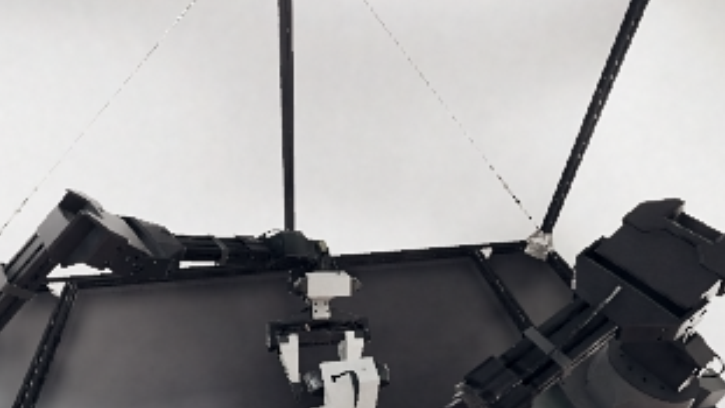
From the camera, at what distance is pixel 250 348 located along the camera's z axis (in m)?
0.746

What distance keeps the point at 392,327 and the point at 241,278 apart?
318 mm

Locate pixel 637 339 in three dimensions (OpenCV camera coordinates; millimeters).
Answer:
(233, 118, 387)

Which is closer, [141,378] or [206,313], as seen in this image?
[141,378]

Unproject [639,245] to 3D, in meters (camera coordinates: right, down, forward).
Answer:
(0.249, 0.042, 0.421)

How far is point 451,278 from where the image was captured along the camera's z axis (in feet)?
3.120

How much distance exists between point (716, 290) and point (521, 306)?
487 mm

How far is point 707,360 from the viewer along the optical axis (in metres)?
0.577

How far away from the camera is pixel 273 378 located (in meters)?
0.697

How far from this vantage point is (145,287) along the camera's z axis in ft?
2.791

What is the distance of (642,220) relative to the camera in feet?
1.410

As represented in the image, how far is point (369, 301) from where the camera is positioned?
34.23 inches

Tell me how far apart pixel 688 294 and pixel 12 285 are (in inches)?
23.56

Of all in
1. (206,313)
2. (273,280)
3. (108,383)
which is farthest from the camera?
(273,280)

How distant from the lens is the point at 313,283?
590 millimetres

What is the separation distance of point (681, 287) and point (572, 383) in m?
0.386

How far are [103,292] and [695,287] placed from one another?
89.0 cm

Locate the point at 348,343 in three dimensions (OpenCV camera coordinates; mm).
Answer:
(-22, 208, 646)

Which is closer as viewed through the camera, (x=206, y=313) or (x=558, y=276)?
(x=206, y=313)

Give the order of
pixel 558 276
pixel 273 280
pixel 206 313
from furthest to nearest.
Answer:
pixel 558 276 > pixel 273 280 > pixel 206 313

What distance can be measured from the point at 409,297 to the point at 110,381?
537 millimetres

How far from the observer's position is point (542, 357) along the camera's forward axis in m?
0.377
